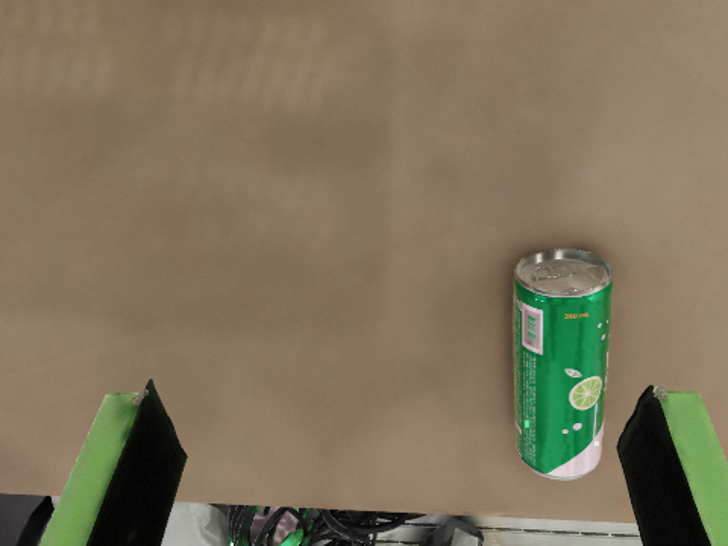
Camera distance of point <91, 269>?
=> It's roughly 0.348 m from the lens.
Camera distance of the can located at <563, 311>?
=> It's roughly 0.280 m from the lens.
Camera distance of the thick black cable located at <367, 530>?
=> It's roughly 0.562 m from the lens.
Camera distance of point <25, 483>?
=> It's roughly 0.435 m from the lens.
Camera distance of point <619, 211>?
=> It's roughly 0.308 m from the lens.
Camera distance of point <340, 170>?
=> It's roughly 0.309 m from the lens.
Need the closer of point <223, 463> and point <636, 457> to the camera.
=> That's point <636, 457>.
